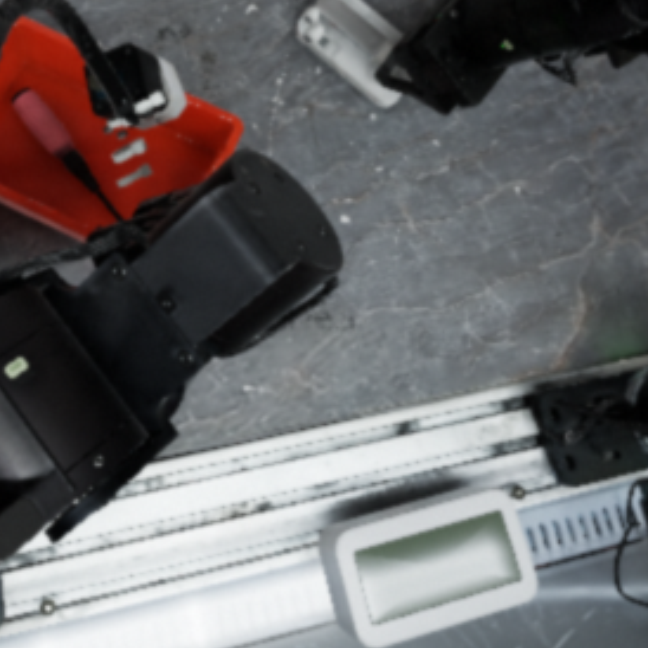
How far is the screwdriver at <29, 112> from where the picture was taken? It's roughly 609 millimetres from the lens.
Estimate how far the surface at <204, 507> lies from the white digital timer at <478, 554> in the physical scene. approx 190 millimetres
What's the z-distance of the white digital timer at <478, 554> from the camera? I'd estimate 632 millimetres.
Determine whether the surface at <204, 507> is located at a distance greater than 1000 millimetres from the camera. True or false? False.
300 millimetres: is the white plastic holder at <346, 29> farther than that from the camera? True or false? True.
